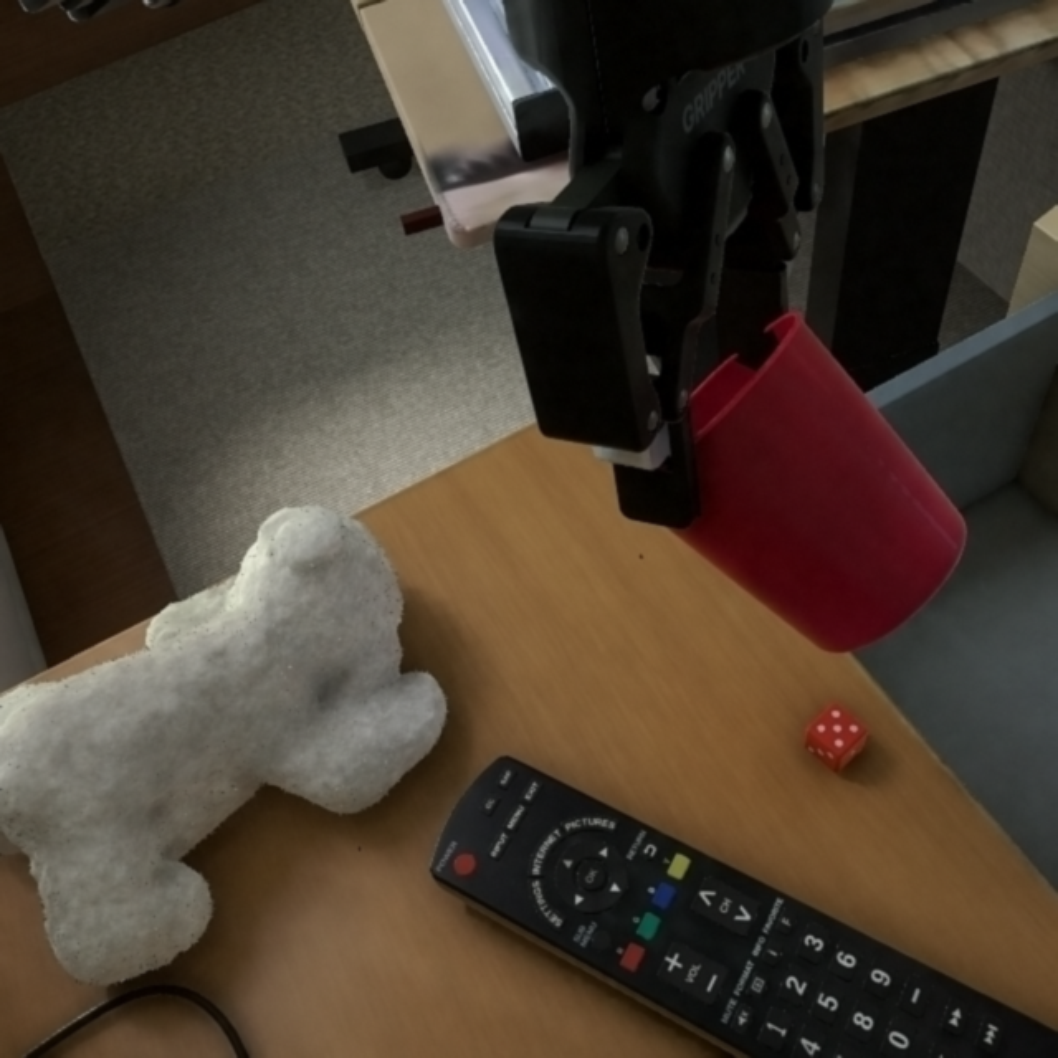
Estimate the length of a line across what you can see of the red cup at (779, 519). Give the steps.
True size ≈ 6.2 cm
Edge pixels: (717, 569), (892, 429)
Size in pixels = sqrt((892 - 717)^2 + (569 - 429)^2) = 224 px
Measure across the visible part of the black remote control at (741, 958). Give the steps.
True size ≈ 5.0 cm
Edge pixels: (702, 1038), (776, 889)
Size in pixels = sqrt((776 - 702)^2 + (1038 - 889)^2) = 166 px
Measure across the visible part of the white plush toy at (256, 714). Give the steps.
True size ≈ 14.7 cm
Edge pixels: (31, 866), (401, 617)
Size in pixels = sqrt((401 - 31)^2 + (866 - 617)^2) = 446 px
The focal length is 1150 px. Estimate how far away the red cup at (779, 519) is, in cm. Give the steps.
Distance from the camera = focal length * true size / size in pixels = 1150 * 6.2 / 224 = 31.8 cm
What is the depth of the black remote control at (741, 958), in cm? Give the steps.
Distance from the camera = focal length * true size / size in pixels = 1150 * 5.0 / 166 = 34.6 cm
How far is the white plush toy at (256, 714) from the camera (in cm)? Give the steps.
Distance from the camera = focal length * true size / size in pixels = 1150 * 14.7 / 446 = 37.9 cm
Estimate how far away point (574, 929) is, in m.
0.365
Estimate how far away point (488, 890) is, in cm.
37.6
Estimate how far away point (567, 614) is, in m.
0.460
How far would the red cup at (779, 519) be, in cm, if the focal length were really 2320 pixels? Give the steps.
Distance from the camera = focal length * true size / size in pixels = 2320 * 6.2 / 224 = 64.2 cm
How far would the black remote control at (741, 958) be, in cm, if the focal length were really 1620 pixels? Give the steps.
Distance from the camera = focal length * true size / size in pixels = 1620 * 5.0 / 166 = 48.8 cm
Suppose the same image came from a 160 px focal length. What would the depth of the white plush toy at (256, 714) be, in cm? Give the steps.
Distance from the camera = focal length * true size / size in pixels = 160 * 14.7 / 446 = 5.3 cm
